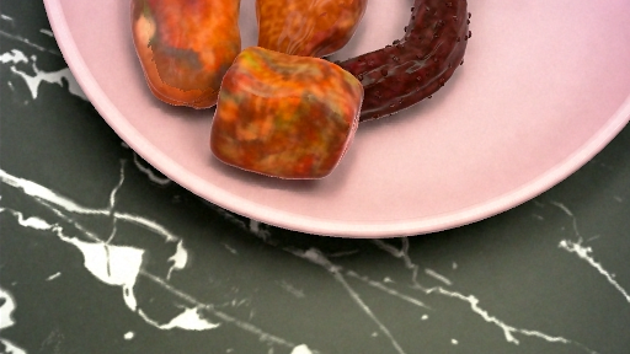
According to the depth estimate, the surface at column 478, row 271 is 63 centimetres from the camera.
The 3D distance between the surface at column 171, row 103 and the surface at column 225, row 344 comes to 7 centimetres.
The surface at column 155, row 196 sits 64 centimetres from the camera.
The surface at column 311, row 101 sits 60 centimetres from the camera.
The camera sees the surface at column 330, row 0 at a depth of 62 centimetres.
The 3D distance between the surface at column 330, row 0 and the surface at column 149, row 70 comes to 6 centimetres.
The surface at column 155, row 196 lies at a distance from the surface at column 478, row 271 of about 10 centimetres.
